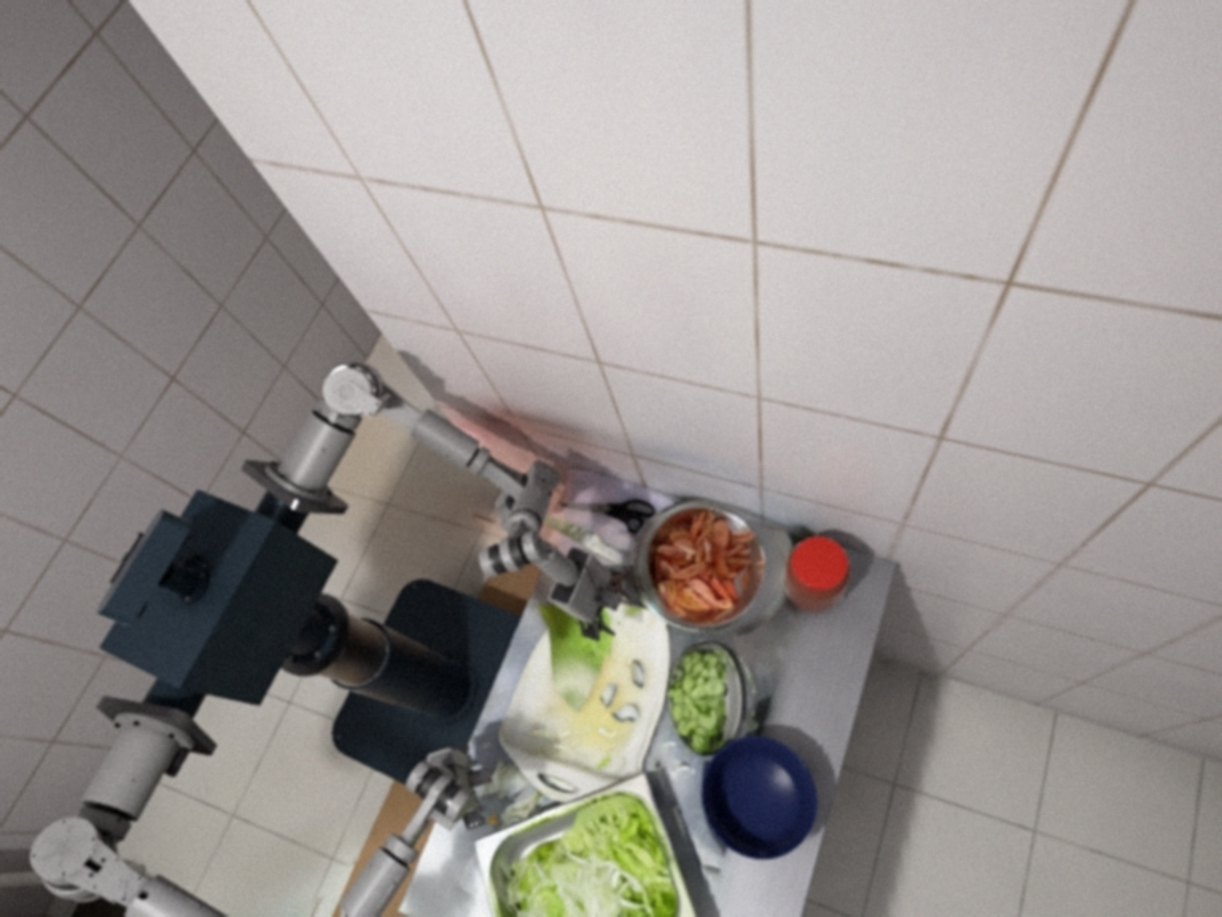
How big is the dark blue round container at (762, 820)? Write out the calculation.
Physical size ≈ 19.3 cm
Opposite edges: (702, 797), (817, 797)
Size in the image = 817 − 702 = 115 px
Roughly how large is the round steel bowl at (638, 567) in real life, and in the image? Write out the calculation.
Physical size ≈ 26.4 cm
Opposite edges: (630, 565), (765, 565)
Size in the image = 765 − 630 = 135 px
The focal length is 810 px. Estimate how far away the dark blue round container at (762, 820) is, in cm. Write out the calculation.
Distance = focal length × physical size / size in the image = 810 × 19.3 / 115 = 135.9 cm
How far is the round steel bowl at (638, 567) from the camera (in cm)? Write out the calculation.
Distance = focal length × physical size / size in the image = 810 × 26.4 / 135 = 158.4 cm
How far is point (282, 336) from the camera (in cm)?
263.2
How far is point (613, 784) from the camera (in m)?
1.415
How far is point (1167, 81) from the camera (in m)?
0.560
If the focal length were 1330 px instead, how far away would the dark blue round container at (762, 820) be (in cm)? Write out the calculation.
Distance = focal length × physical size / size in the image = 1330 × 19.3 / 115 = 223.2 cm
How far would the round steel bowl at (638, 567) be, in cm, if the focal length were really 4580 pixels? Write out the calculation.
Distance = focal length × physical size / size in the image = 4580 × 26.4 / 135 = 895.6 cm
